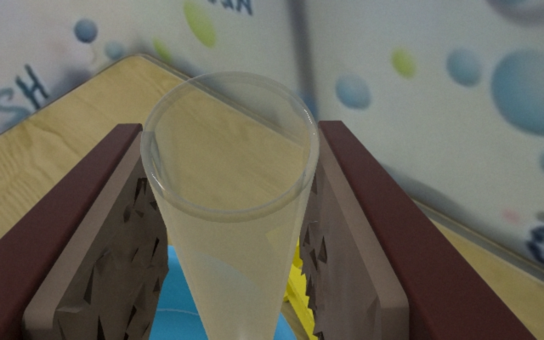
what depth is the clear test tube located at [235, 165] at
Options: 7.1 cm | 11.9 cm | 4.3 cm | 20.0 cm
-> 7.1 cm
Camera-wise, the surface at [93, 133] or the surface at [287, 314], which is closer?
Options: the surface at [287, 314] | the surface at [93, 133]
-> the surface at [287, 314]
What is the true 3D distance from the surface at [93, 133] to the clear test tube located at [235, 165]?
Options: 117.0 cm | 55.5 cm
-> 55.5 cm
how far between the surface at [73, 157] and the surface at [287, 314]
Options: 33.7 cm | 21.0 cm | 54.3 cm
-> 33.7 cm
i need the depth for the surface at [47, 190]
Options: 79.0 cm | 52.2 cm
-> 52.2 cm
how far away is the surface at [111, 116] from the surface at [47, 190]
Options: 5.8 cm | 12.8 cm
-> 12.8 cm
